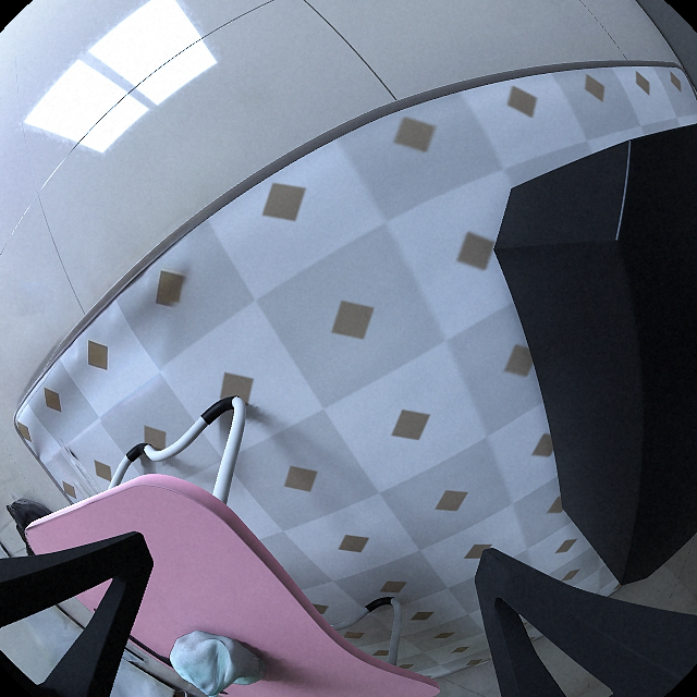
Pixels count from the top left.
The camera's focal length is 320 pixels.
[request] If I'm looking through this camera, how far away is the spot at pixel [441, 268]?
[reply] 40.3 centimeters.
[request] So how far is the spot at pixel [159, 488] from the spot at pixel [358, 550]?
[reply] 45.6 centimeters.
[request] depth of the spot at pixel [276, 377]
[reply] 43.6 centimeters.
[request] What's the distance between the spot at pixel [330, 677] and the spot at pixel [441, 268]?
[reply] 56.8 centimeters.
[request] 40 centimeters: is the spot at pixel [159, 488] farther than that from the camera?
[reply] No.
